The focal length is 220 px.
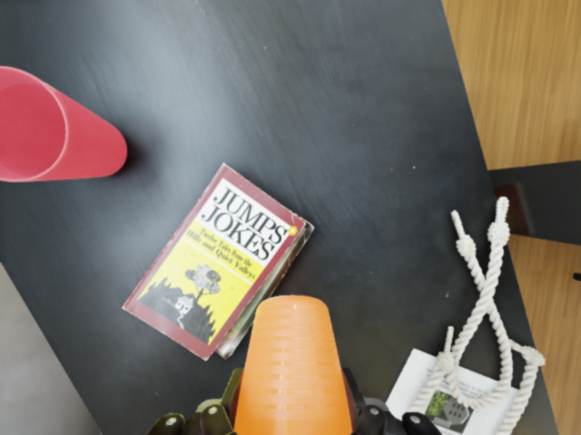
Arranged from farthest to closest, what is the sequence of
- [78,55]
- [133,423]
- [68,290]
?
[133,423] > [68,290] > [78,55]

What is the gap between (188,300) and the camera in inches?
9.13

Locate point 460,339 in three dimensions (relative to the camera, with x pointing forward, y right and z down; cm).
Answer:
(27.5, 20.9, 15.0)

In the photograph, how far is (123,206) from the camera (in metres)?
0.244

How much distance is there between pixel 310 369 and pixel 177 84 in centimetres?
28.3

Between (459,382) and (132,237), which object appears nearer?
(132,237)

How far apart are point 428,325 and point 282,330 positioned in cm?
24.0

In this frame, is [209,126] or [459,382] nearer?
[209,126]

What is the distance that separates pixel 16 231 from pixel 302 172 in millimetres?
312

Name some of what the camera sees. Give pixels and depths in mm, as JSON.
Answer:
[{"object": "white rope", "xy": [487, 286], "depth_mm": 266}]

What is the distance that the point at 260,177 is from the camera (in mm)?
252

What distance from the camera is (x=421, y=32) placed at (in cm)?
24.9

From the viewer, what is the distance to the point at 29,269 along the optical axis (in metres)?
0.243

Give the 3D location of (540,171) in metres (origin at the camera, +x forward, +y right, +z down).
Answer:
(0.454, 0.506, -0.093)

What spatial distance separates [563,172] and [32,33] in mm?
793

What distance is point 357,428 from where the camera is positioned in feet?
0.349

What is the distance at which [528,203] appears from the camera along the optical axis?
1.546 ft

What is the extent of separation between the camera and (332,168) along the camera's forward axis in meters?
0.257
